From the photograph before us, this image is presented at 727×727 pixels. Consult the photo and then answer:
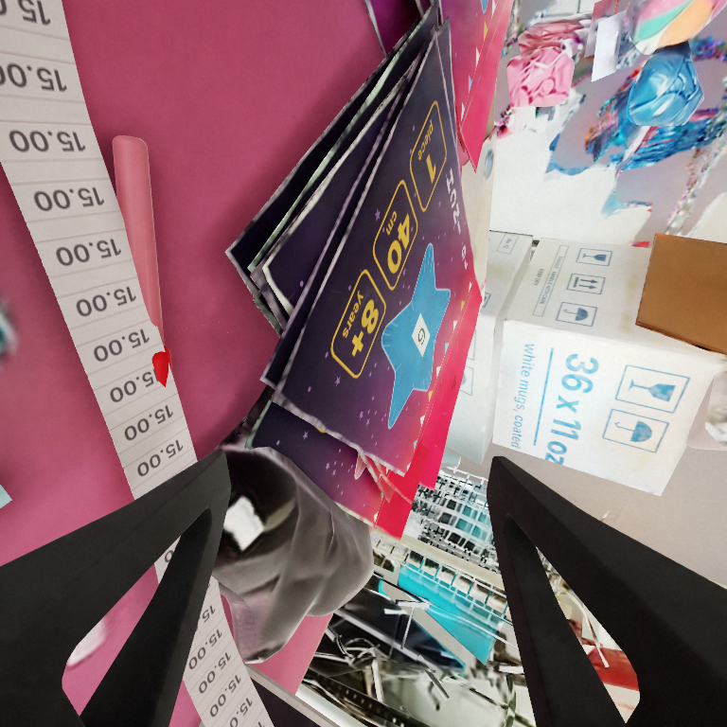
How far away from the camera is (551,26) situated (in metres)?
0.617

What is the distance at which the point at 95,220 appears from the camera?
0.104m

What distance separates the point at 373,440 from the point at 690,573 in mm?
174

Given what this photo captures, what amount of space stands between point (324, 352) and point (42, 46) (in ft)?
0.359

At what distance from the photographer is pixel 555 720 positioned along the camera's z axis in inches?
3.16

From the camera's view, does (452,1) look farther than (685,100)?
No

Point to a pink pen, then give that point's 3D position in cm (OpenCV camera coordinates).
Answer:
(140, 229), at (-5.8, -3.5, 11.1)

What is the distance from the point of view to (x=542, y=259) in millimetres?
817

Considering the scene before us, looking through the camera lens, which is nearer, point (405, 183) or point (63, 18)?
point (63, 18)

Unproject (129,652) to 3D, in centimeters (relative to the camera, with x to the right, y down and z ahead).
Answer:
(-4.7, 5.9, 8.7)

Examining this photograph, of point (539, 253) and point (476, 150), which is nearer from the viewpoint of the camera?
point (476, 150)

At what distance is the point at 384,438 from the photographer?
0.246 m

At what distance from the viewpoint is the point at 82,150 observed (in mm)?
101

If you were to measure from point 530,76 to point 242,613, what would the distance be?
693 mm

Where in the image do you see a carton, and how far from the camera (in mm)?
[596, 378], 697 mm

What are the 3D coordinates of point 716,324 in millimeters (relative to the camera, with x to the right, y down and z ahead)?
(505, -56, 614)

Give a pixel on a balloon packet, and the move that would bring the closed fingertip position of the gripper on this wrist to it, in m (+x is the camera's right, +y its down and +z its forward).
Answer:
(284, 270), offset (-0.024, -0.060, 0.023)

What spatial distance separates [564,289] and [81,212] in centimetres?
77.5

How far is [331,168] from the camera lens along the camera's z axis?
16.0 cm

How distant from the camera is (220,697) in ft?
0.541
